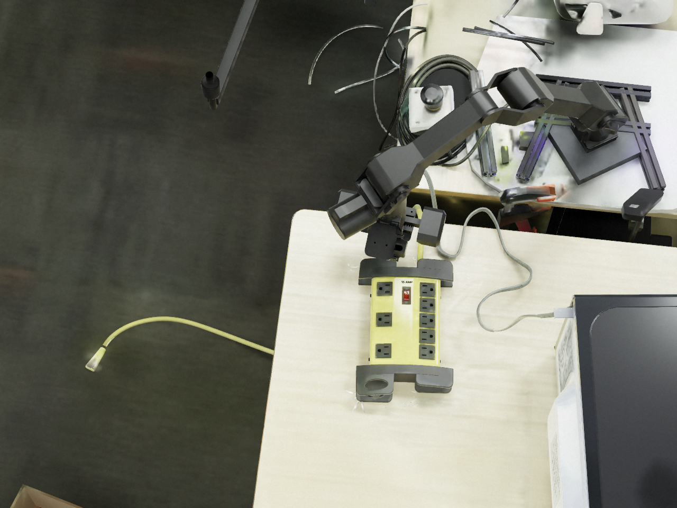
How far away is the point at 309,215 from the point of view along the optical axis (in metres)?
2.883

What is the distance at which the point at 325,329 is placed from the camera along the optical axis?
2797mm

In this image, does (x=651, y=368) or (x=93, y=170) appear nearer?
(x=651, y=368)

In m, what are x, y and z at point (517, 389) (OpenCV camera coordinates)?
(0.302, 0.229, 2.756)

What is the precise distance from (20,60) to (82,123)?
0.233 m

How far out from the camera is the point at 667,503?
2.414 metres

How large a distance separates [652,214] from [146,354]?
1.262 m

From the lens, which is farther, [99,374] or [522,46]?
[99,374]

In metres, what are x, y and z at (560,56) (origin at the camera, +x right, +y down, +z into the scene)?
(0.411, -0.366, 3.015)

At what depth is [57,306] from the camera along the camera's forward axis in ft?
12.096

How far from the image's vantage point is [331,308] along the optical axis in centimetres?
281.3

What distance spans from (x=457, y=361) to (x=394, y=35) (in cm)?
140.2

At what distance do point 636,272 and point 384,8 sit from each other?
1.390 m

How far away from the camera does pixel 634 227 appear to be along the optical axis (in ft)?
9.625

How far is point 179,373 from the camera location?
362.5 centimetres

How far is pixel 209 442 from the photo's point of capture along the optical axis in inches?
140.21

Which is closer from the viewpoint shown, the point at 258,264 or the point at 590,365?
the point at 590,365
